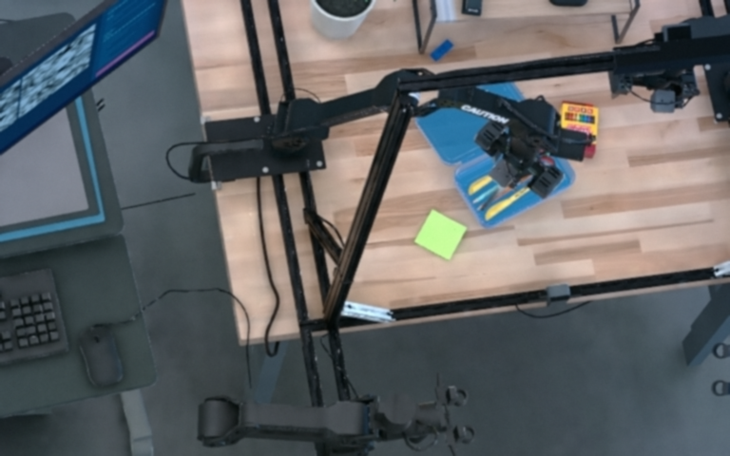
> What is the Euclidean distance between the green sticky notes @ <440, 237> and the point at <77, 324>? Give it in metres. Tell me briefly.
0.72 m or so.
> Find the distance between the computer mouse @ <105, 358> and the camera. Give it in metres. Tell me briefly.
Estimated at 4.56 m.
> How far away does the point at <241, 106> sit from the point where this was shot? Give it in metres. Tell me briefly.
Around 4.88 m.
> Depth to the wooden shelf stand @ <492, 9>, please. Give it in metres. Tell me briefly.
That's 4.85 m.
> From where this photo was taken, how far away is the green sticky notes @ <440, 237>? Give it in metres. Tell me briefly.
It's about 4.82 m away.
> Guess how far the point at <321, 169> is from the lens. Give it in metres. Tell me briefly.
It's about 4.83 m away.
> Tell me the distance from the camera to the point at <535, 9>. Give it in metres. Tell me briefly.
About 4.86 m.
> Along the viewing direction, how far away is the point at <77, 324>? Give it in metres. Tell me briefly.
About 4.61 m from the camera.
